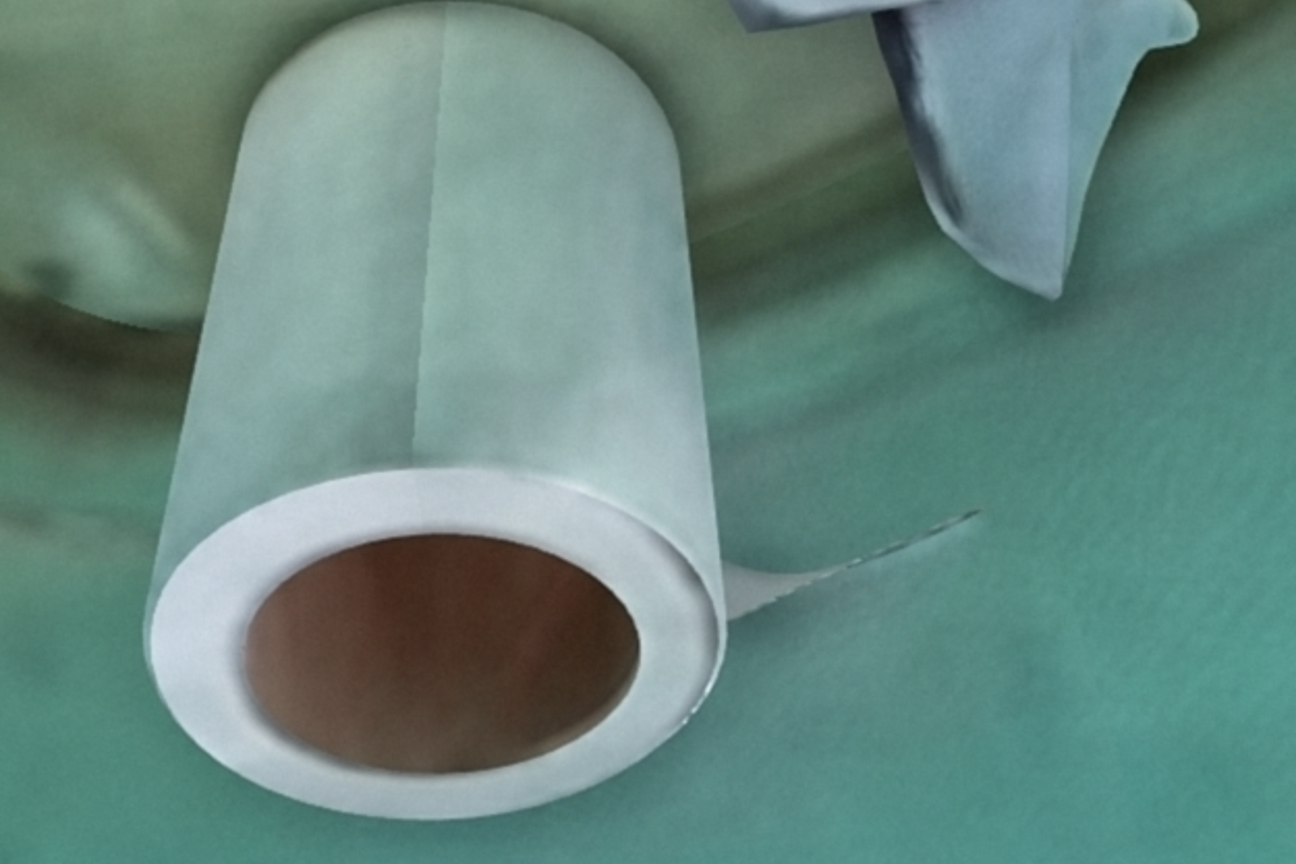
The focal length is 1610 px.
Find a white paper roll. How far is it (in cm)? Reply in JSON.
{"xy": [525, 446], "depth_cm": 17.8}
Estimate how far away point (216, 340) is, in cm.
20.4
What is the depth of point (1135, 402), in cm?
25.2
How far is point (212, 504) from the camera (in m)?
0.177
